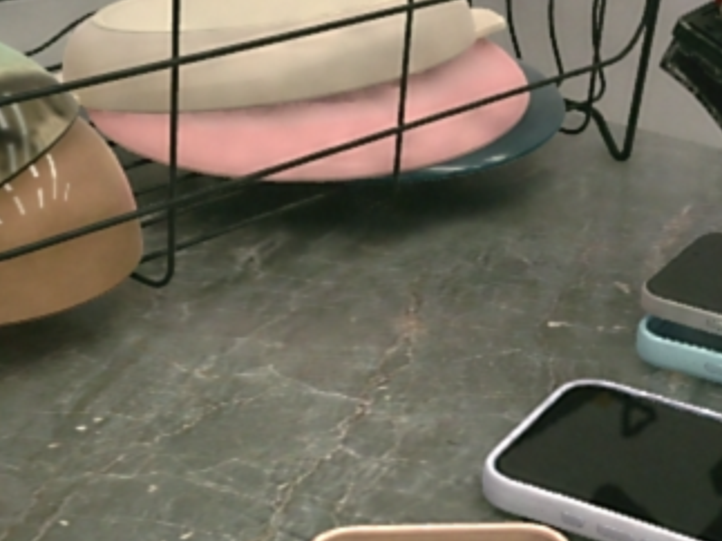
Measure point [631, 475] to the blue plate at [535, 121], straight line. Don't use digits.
two hundred sixty-one millimetres

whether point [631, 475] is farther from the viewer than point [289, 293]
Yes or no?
no

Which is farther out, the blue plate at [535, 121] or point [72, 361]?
the blue plate at [535, 121]

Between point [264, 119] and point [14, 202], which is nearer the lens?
point [14, 202]

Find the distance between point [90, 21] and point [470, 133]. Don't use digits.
one hundred ninety millimetres

